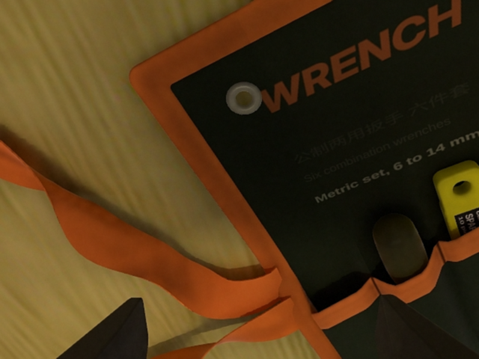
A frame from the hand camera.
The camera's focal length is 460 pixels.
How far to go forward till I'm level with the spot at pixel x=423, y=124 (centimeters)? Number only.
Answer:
5.8
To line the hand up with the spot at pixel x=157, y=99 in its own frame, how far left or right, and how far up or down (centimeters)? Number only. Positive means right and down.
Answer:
(-3.2, -3.7)
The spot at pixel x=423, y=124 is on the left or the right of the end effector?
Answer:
right
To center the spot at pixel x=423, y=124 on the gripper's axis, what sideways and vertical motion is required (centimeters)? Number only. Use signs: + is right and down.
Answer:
(5.4, -2.8)
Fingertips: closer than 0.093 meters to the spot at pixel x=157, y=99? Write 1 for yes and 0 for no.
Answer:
1
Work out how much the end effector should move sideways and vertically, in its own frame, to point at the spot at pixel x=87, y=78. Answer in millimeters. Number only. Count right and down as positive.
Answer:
(-53, -43)
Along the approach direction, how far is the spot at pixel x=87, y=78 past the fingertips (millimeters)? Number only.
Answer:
56
